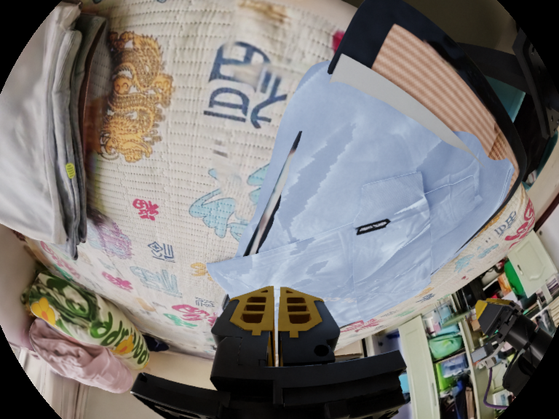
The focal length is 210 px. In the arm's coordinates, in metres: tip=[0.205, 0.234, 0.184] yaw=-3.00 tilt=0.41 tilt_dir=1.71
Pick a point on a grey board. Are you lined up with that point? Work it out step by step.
Grey board: at (409, 106)
Going straight down, the gripper lands at: (277, 192)
Offset right in the picture: about 0.127 m
Offset up in the picture: about 0.107 m
Picture right, in the arm's axes = (cos(yaw), sin(yaw)) = (cos(-3.00), sin(-3.00)) = (-0.990, -0.141)
Picture up, in the arm's axes = (-sin(yaw), cos(yaw)) = (0.141, -0.990)
Move = offset right * picture right + offset up * picture up = 0.127 * (-0.990, -0.141) + 0.107 * (0.141, -0.990) = (-0.111, -0.124) m
Goal = tip + move = (0.205, 0.234) + (-0.111, -0.124) = (0.094, 0.110) m
Length of the move = sqrt((-0.111)^2 + (-0.124)^2) = 0.166 m
Lined up (within 0.02 m)? 0.166 >= 0.02, so no
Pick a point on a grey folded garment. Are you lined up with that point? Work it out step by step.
Grey folded garment: at (64, 143)
Going straight down, the gripper lands at: (277, 192)
Offset right in the picture: about -0.220 m
Offset up in the picture: about 0.106 m
Picture right, in the arm's axes = (cos(yaw), sin(yaw)) = (cos(-3.00), sin(-3.00)) = (-0.990, -0.141)
Picture up, in the arm's axes = (-sin(yaw), cos(yaw)) = (0.141, -0.990)
Move = offset right * picture right + offset up * picture up = -0.220 * (-0.990, -0.141) + 0.106 * (0.141, -0.990) = (0.233, -0.074) m
Goal = tip + move = (0.205, 0.234) + (0.233, -0.074) = (0.438, 0.160) m
Length of the move = sqrt(0.233^2 + (-0.074)^2) = 0.244 m
Lined up (within 0.02 m)? 0.244 >= 0.02, so no
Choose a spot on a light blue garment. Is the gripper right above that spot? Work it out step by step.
Light blue garment: at (411, 195)
Going straight down, the gripper lands at: (277, 192)
Offset right in the picture: about 0.162 m
Offset up in the picture: about 0.006 m
Picture right, in the arm's axes = (cos(yaw), sin(yaw)) = (cos(-3.00), sin(-3.00)) = (-0.990, -0.141)
Picture up, in the arm's axes = (-sin(yaw), cos(yaw)) = (0.141, -0.990)
Move = offset right * picture right + offset up * picture up = 0.162 * (-0.990, -0.141) + 0.006 * (0.141, -0.990) = (-0.160, -0.029) m
Goal = tip + move = (0.205, 0.234) + (-0.160, -0.029) = (0.045, 0.205) m
Length of the move = sqrt((-0.160)^2 + (-0.029)^2) = 0.163 m
Lined up (within 0.02 m)? 0.163 >= 0.02, so no
